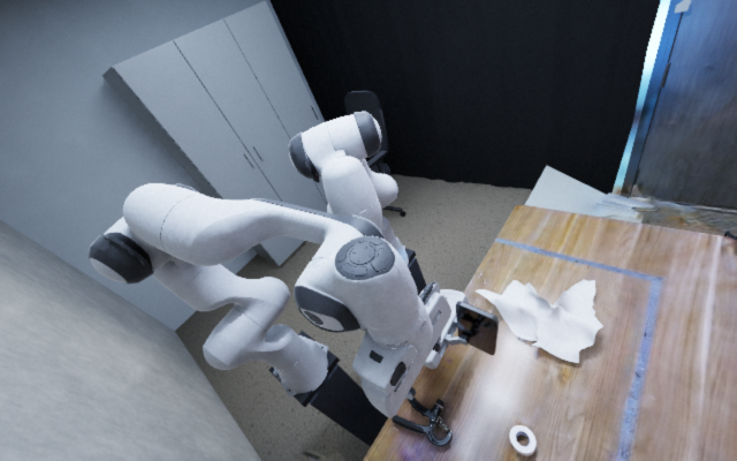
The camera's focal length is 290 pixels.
[request] For this photo, is the black phone at [475, 318] or pixel [80, 323] closer to the camera?
[reply] The black phone at [475, 318]
[request] For this photo, is pixel [74, 429] or the white tape roll at [531, 445] closer to the camera?
[reply] The white tape roll at [531, 445]
[request] For this photo, is pixel [424, 297] or pixel [583, 68] closer to the camera?
[reply] Pixel [424, 297]
[request] For this photo, is the white cloth at [517, 305] or pixel [223, 209] closer to the camera?
[reply] Pixel [223, 209]
[request] For this photo, is the black hand grip exerciser at [422, 409] or pixel [473, 322] closer to the camera?
[reply] Pixel [473, 322]
